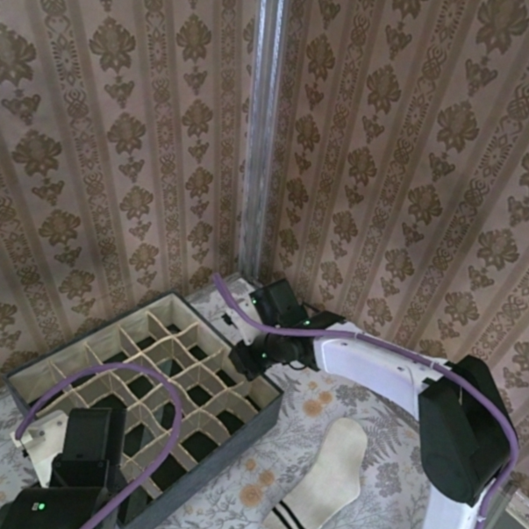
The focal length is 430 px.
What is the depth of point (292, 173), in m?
0.923
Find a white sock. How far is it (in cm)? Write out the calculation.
Location: (344, 487)
Endpoints: (304, 475), (345, 505)
Apparent size = sqrt((345 - 304)^2 + (505 - 475)^2) = 51 px
Real size ≈ 9.0 cm
Distance = focal length * real size / apparent size = 430 * 9.0 / 51 = 75.9 cm
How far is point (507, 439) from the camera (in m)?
0.457
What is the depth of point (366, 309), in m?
0.948
